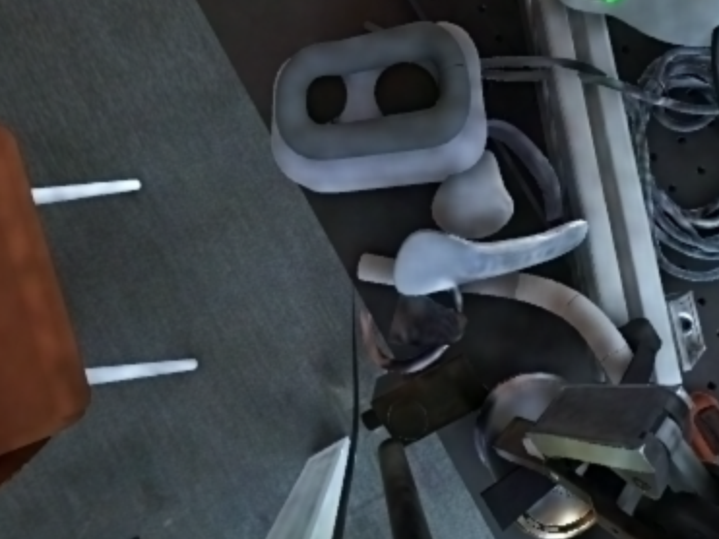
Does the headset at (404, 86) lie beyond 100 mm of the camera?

yes

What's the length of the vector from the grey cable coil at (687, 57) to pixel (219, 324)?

1119 mm

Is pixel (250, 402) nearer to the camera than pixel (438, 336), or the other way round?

pixel (438, 336)

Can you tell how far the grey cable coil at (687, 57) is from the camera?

248 mm

